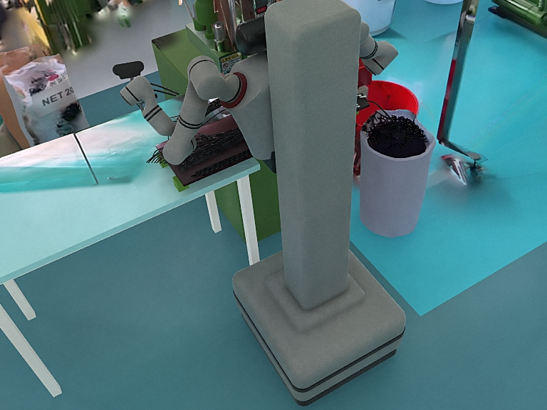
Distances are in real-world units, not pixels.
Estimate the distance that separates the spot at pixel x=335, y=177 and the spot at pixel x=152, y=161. around 0.69 metres
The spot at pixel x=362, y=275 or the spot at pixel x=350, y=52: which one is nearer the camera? the spot at pixel x=350, y=52
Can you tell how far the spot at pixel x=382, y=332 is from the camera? around 2.09 metres
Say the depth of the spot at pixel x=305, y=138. around 1.52 metres
